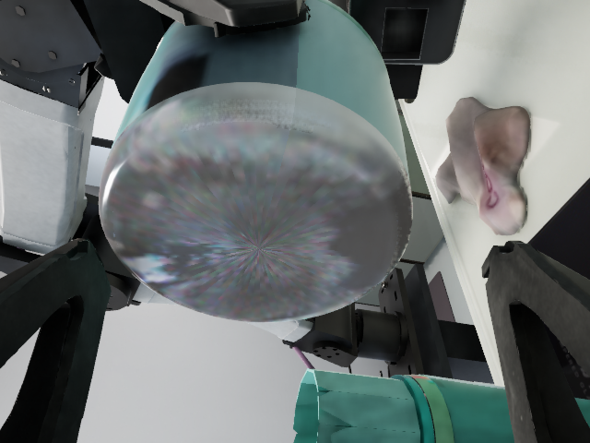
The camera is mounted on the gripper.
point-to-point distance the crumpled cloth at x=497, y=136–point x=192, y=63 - 45.3 cm.
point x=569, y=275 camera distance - 7.1 cm.
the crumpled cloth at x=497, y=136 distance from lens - 44.1 cm.
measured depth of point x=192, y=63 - 6.5 cm.
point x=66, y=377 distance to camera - 8.0 cm.
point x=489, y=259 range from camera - 9.2 cm.
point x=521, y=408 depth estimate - 7.8 cm.
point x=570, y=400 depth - 7.6 cm.
